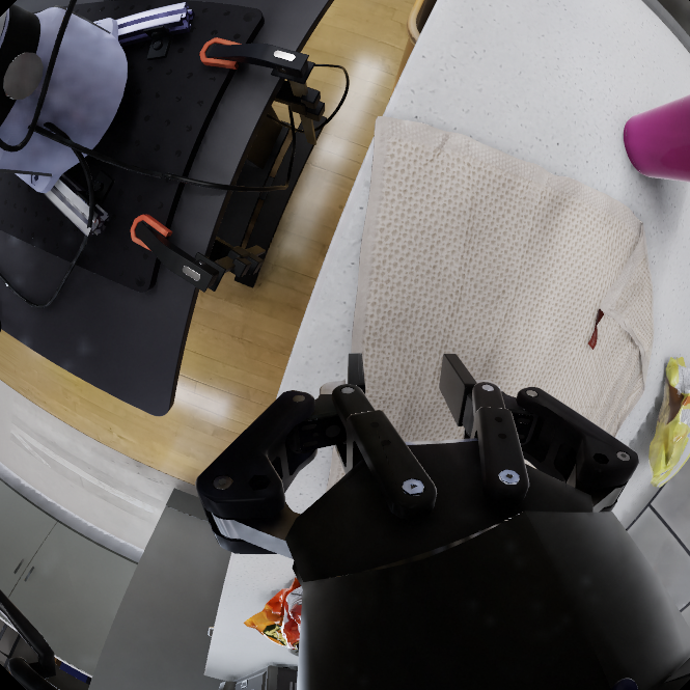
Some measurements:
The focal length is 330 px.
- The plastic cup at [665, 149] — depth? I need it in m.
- That's 0.129 m.
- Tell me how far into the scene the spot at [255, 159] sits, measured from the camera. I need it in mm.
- Looks like 770 mm.
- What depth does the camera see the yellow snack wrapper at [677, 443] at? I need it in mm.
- 207 mm or so.
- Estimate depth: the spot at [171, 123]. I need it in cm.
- Roughly 22.5 cm.
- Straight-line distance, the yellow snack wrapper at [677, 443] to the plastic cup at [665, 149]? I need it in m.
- roughly 0.284 m
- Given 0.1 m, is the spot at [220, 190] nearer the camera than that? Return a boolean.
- False
